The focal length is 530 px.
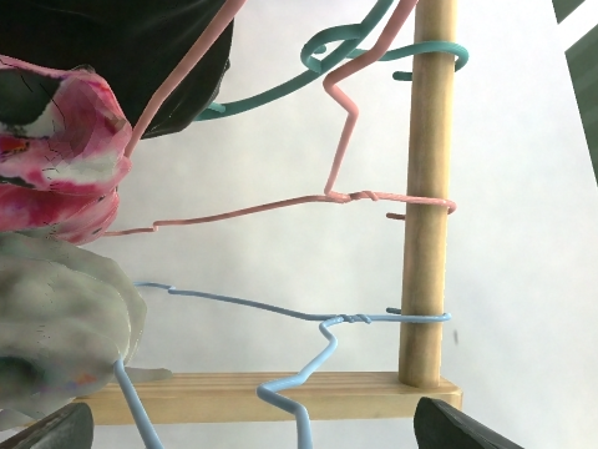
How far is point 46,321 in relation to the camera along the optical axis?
0.223 meters

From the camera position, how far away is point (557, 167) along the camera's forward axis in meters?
0.703

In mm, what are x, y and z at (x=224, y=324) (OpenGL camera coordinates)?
(-74, -100, -523)

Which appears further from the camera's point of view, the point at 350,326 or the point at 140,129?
the point at 350,326

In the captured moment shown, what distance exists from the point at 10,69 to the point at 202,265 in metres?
0.359

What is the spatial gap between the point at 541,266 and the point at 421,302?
349 mm

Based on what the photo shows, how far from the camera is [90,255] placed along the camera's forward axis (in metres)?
0.292

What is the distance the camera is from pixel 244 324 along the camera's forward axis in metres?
0.528

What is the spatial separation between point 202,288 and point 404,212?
9.83 inches

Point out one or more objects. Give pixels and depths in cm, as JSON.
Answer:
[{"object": "teal hanger", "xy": [358, 33], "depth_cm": 31.8}, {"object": "pink hanger", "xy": [353, 109], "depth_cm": 19.8}, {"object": "blue hanger", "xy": [274, 399], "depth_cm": 17.5}]

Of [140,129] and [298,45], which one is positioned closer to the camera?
[140,129]

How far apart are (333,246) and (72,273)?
35.3 centimetres

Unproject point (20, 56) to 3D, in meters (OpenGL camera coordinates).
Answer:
(-0.125, 0.075, -0.229)

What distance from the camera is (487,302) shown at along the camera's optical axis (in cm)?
61.2

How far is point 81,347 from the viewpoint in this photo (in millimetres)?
210

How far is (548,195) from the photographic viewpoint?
68.5cm

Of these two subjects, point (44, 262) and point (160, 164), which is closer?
point (44, 262)

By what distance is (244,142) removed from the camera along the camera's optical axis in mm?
594
